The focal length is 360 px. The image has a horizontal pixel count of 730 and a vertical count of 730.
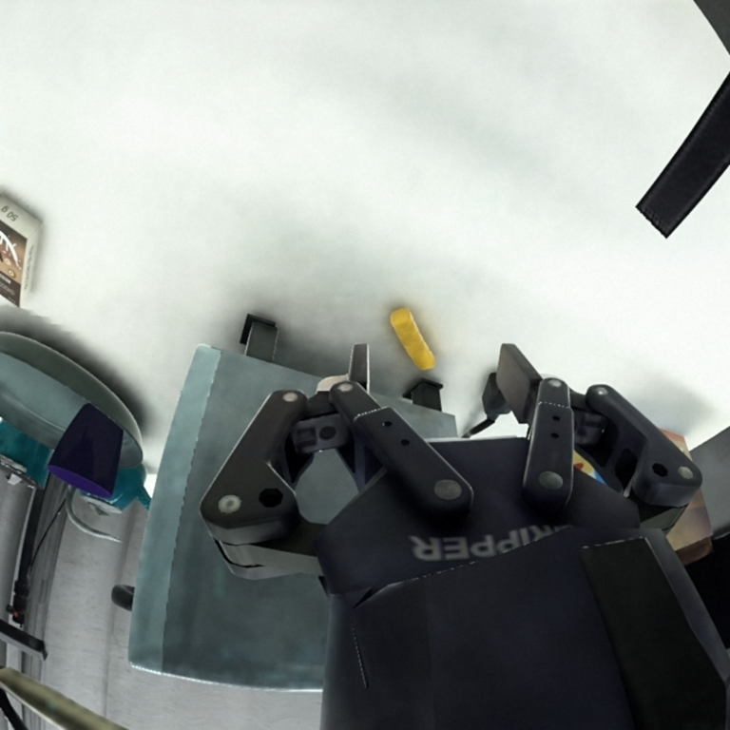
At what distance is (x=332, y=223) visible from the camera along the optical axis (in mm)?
168

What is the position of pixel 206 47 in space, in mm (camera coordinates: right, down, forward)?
(-63, -127, 94)

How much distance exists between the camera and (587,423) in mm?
115

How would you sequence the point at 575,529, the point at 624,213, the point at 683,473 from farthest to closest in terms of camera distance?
the point at 624,213 > the point at 683,473 > the point at 575,529

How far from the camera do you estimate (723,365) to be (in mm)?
252

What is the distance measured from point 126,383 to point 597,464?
35.2 cm

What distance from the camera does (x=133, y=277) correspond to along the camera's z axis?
18.9 cm

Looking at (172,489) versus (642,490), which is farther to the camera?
(172,489)

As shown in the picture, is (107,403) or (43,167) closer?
(43,167)

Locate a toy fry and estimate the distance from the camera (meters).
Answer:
[412,336], 0.218 meters

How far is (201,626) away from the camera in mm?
112

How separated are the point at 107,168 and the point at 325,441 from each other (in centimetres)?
17.2

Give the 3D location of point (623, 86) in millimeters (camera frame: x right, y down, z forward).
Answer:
(114, -123, 96)

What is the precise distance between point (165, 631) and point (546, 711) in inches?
5.85

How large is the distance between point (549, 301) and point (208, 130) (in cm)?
21.1

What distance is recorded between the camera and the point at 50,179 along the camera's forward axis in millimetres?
127

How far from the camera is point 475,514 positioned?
2.93 inches

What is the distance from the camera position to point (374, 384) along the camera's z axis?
27.7 cm
